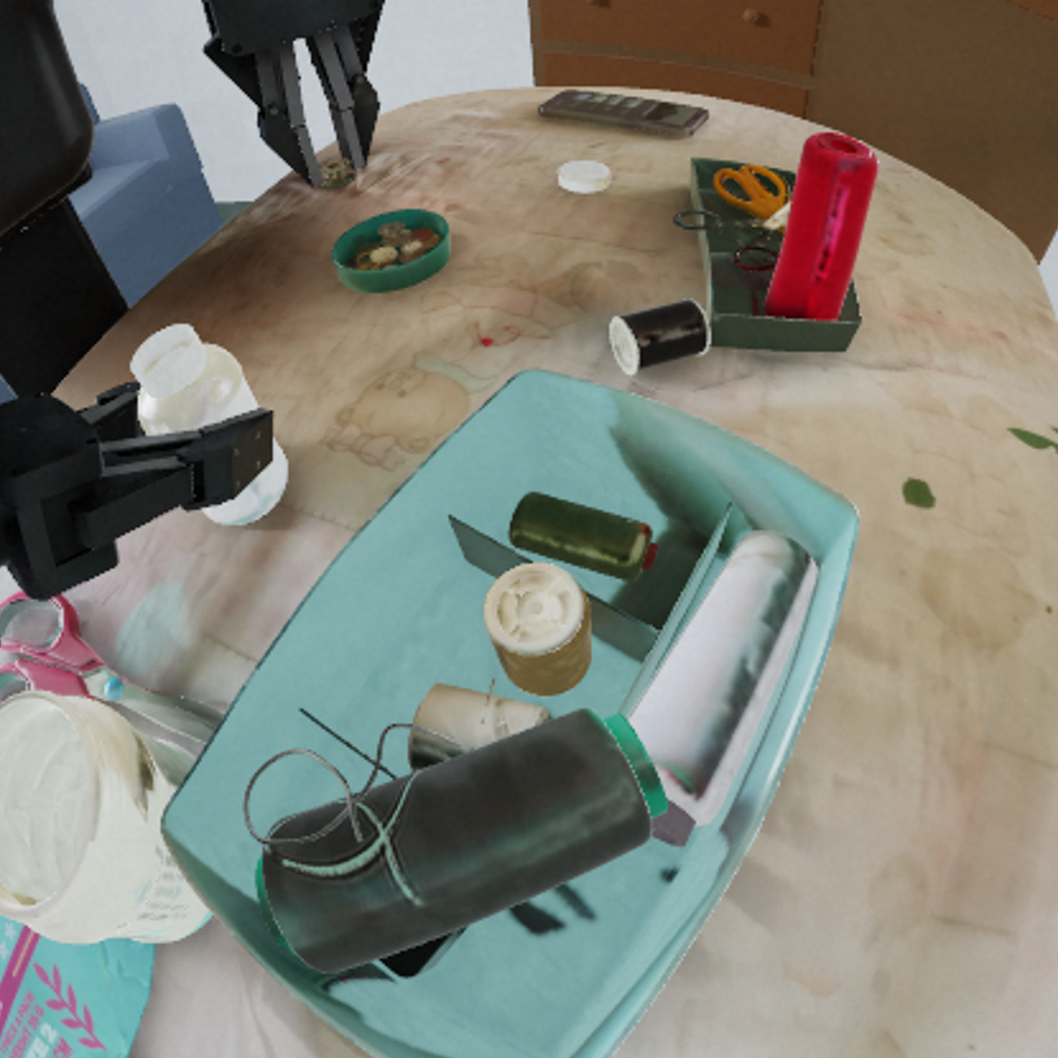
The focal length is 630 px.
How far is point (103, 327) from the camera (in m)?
0.483
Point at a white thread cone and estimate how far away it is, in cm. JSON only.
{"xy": [735, 671], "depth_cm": 19.8}
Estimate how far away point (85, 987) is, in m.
0.170
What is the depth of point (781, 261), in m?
0.310
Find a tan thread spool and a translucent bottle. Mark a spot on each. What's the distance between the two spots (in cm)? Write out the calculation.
Tan thread spool: at (523, 630), depth ~ 20.8 cm
Translucent bottle: at (169, 393), depth ~ 22.7 cm
Difference in the image plane ~ 18.0 cm
Depth difference = 22.7 - 20.8 = 1.9 cm
Distance = sqrt(difference in the image plane**2 + depth difference**2) = sqrt(18.0**2 + 1.9**2) = 18.1 cm
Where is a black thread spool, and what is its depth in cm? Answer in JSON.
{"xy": [659, 340], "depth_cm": 30.7}
